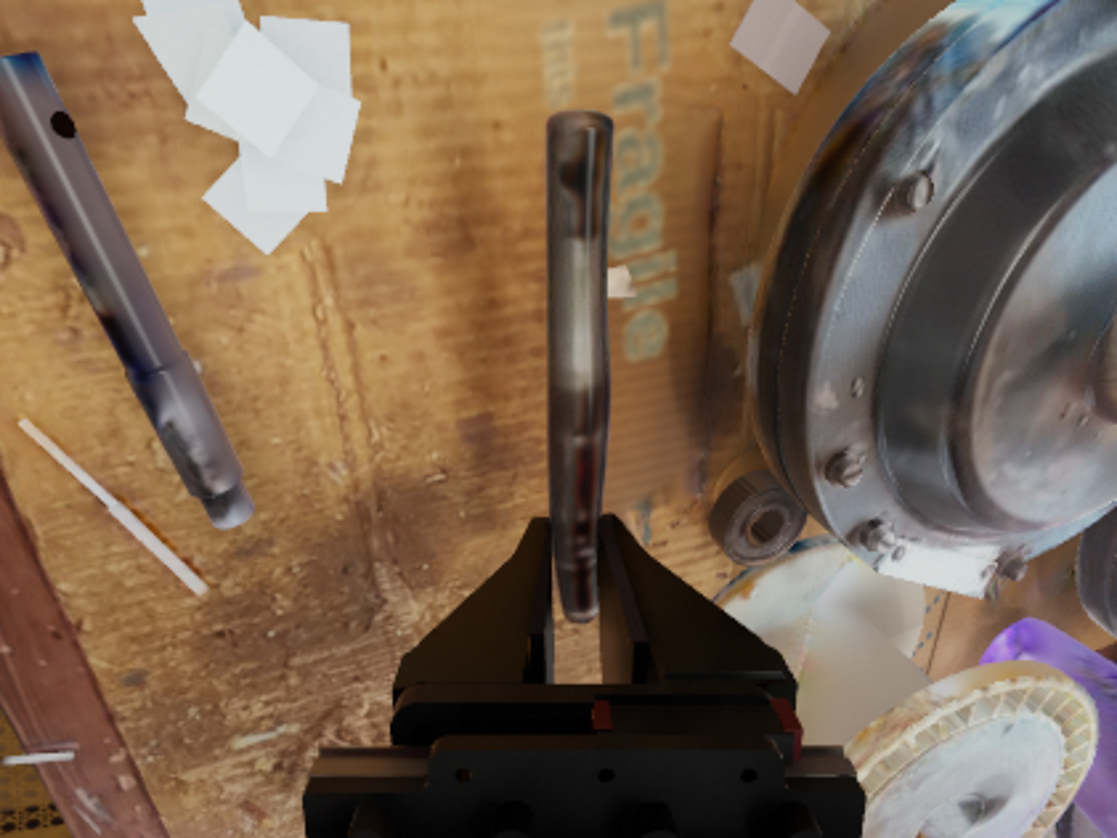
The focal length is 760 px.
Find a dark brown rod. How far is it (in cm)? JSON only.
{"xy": [571, 271], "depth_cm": 16.1}
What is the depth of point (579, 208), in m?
0.154
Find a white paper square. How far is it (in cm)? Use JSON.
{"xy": [250, 107], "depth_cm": 17.0}
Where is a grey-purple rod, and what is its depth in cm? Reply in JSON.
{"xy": [35, 152], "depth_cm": 15.6}
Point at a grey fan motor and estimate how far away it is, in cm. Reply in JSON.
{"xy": [1054, 221], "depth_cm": 17.3}
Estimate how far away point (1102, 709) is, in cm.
31.3
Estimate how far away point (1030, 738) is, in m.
0.249
